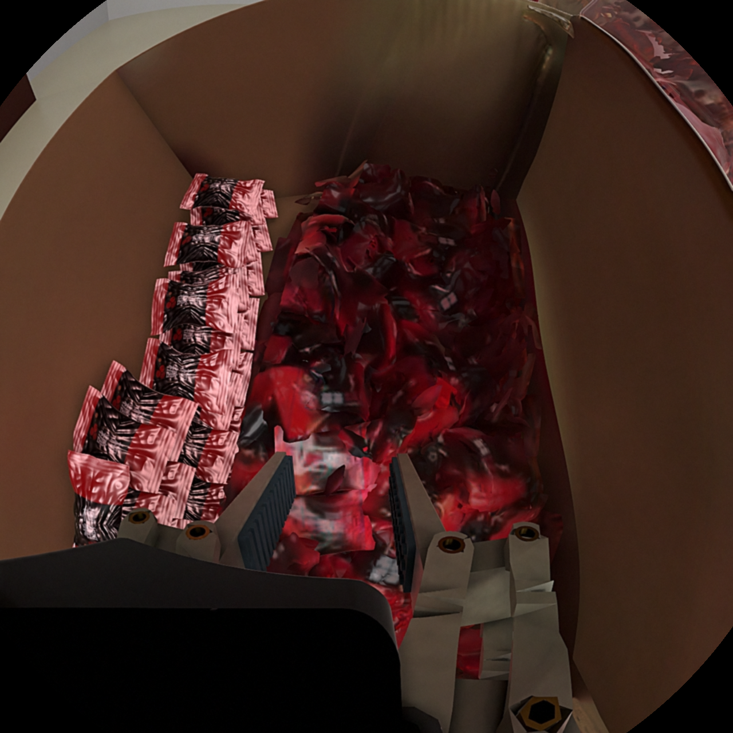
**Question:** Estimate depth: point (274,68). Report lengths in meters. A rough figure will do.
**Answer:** 0.13 meters

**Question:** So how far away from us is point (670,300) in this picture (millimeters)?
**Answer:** 71 millimeters

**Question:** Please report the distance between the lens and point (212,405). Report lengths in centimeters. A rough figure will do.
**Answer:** 17 centimeters

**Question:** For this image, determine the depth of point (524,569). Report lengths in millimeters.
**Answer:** 47 millimeters

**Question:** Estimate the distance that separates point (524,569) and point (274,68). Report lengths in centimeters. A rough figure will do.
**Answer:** 26 centimeters

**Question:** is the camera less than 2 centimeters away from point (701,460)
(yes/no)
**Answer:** No

